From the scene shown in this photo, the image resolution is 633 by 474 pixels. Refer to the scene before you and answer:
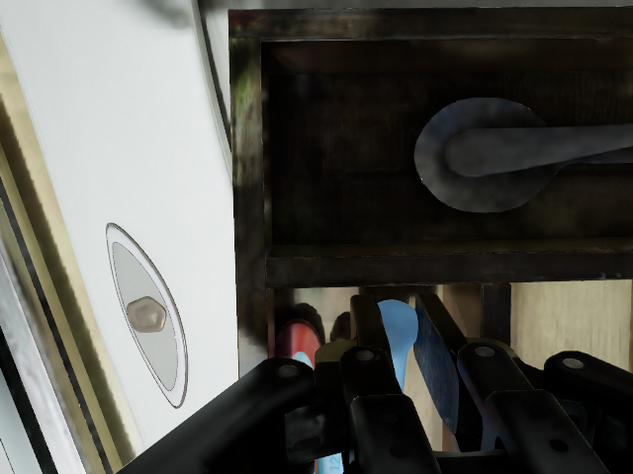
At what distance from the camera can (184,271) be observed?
9.41 inches

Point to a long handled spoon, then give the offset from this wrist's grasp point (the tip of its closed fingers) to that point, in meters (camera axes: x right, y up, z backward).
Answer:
(484,155), offset (0.031, 0.054, -0.003)

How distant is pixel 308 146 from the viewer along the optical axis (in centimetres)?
18.8

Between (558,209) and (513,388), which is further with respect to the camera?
(558,209)

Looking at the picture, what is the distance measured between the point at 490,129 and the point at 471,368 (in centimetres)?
9.0

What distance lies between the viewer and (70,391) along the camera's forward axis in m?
0.302

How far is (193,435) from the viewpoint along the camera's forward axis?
0.099 metres

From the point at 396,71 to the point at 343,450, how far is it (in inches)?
4.90

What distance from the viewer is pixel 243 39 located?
0.473 feet

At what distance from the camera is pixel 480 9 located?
0.147 metres

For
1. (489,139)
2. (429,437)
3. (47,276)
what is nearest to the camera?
(489,139)

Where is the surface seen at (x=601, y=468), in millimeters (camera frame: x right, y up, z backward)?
(44, -36, -83)

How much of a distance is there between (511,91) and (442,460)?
139 millimetres

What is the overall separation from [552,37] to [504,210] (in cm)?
5.9

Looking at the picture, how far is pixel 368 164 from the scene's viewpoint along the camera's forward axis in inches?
7.45

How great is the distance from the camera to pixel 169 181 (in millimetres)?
230

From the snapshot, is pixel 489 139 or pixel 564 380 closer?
pixel 564 380

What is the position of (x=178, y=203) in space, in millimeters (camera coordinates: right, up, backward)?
(-60, 14, -231)
